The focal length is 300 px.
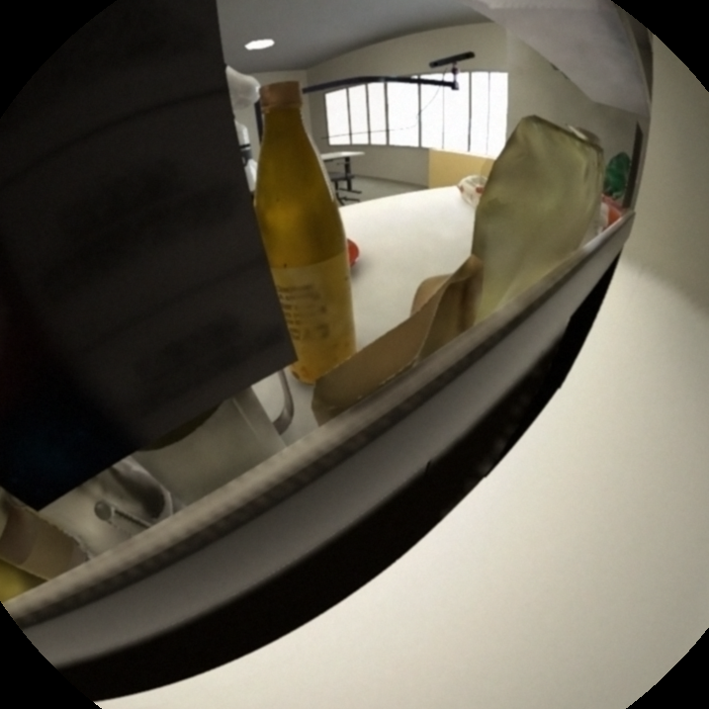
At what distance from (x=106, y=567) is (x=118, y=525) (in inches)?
1.11

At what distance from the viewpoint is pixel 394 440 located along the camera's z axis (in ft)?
0.563

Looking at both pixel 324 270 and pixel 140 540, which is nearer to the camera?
pixel 140 540

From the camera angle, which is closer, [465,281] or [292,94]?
[292,94]

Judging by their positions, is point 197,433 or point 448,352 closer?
point 197,433

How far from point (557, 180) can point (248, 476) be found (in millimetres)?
292

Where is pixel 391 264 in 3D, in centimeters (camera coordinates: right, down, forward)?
(6.2, -15.5, 49.9)

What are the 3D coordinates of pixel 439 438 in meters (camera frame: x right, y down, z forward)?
(0.068, 0.068, 0.229)

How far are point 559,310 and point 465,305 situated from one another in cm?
16.7

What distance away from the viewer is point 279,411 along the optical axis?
0.284 meters

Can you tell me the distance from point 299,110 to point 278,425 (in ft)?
0.792

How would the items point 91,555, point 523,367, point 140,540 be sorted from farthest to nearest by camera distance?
point 523,367
point 91,555
point 140,540

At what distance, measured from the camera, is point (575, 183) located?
191 mm

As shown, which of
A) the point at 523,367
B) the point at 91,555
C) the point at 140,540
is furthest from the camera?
the point at 523,367

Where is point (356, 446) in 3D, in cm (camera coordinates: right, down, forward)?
(0.1, 4.7, 15.0)

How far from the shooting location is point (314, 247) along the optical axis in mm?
206

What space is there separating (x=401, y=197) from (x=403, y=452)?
35.50 inches

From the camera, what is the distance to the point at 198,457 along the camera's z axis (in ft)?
0.438

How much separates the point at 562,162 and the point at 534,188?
1.79 inches

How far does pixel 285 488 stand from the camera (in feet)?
0.434

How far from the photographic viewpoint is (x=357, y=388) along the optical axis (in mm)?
159

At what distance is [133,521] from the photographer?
12.9cm

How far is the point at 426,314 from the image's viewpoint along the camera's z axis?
18.5 centimetres
